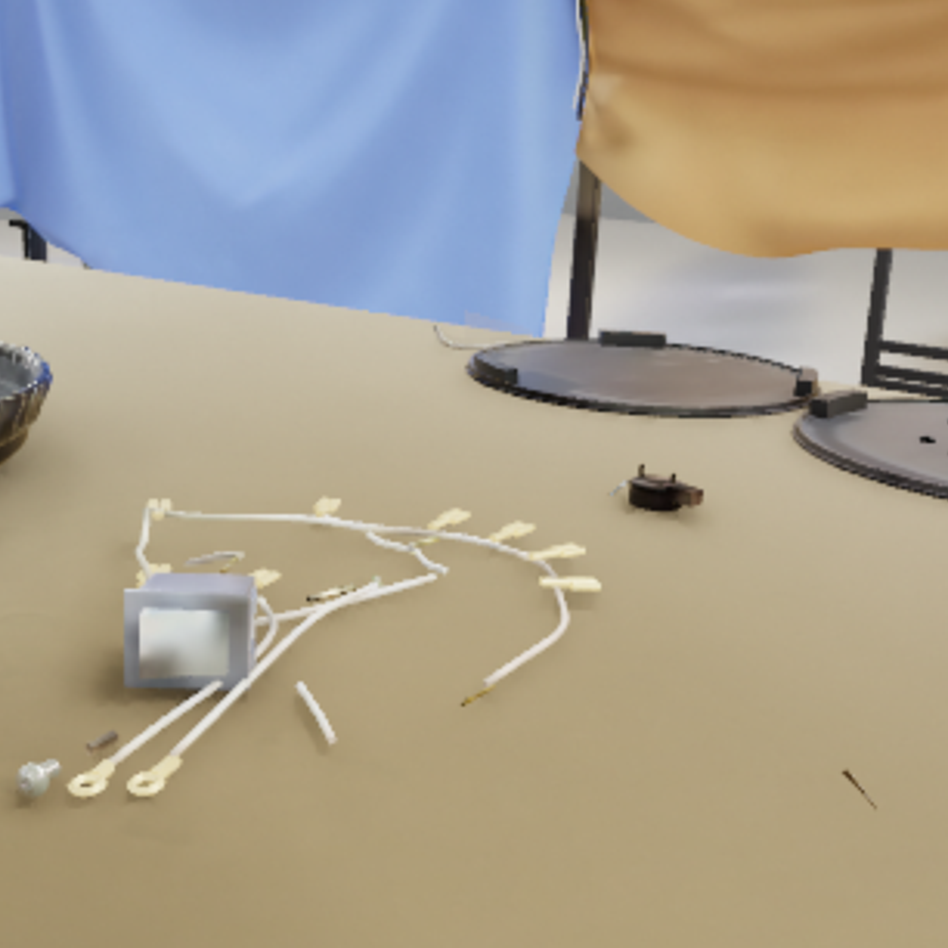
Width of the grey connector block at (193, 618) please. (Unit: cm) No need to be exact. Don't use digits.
Three centimetres

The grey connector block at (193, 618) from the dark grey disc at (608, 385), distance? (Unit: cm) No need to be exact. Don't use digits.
Forty-one centimetres

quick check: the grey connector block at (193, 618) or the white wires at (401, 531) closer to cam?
The grey connector block

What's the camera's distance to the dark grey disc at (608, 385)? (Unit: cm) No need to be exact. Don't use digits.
Sixty-eight centimetres

